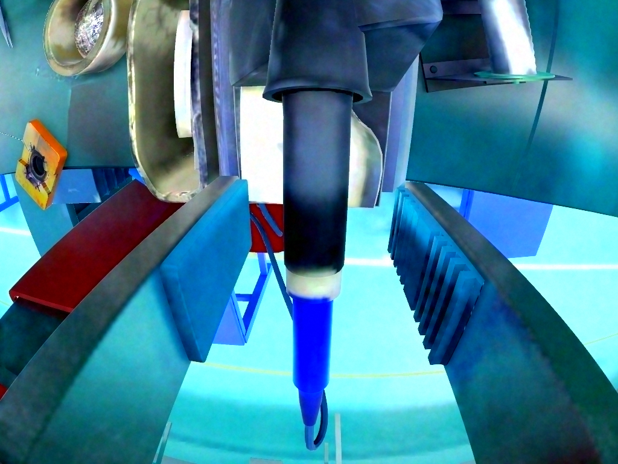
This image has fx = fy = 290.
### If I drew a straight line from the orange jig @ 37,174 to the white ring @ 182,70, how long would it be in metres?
0.30 m

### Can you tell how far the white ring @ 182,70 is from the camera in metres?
0.12 m

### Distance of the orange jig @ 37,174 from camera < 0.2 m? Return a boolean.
false

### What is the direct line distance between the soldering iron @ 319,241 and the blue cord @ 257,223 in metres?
0.19 m

